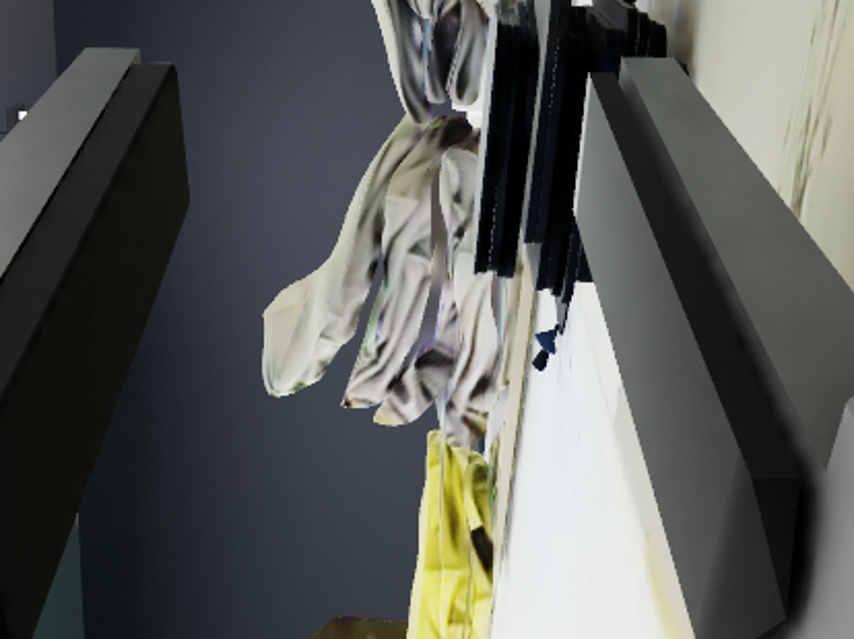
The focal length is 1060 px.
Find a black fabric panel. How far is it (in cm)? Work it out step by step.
Pixel: (479, 227)
Opposite edges: (473, 273), (498, 8)
Size in pixels = √((498 - 473)² + (273 - 8)²) = 266 px
Real size ≈ 11.7 cm
Distance = focal length × real size / size in pixels = 1060 × 11.7 / 266 = 46.6 cm
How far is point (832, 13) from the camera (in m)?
0.275
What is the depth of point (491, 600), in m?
1.119
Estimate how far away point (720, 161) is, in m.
0.066
